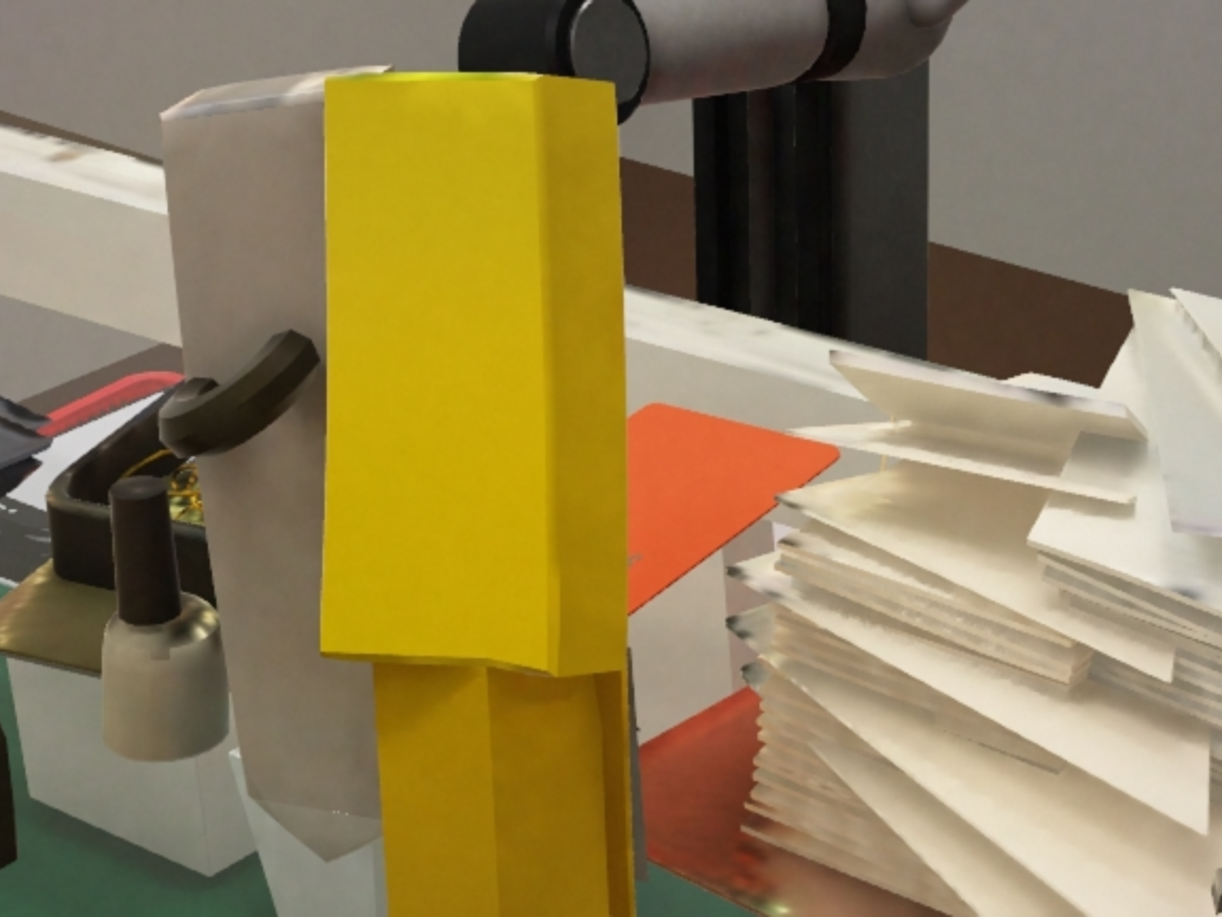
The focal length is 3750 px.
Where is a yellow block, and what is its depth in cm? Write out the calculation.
Pixel: (478, 629)
Endpoints: (324, 501), (627, 489)
Size in pixels = sqrt((627 - 324)**2 + (501 - 489)**2) = 303 px
True size ~ 6.8 cm
Depth = focal length * true size / size in pixels = 3750 * 6.8 / 303 = 84.2 cm
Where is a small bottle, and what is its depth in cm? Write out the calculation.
Pixel: (162, 682)
Endpoints: (165, 624), (165, 759)
Size in pixels = 759 - 624 = 135 px
True size ~ 3.5 cm
Depth = focal length * true size / size in pixels = 3750 * 3.5 / 135 = 97.2 cm
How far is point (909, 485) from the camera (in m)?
0.933
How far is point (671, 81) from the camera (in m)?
1.589
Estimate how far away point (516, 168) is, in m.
0.795
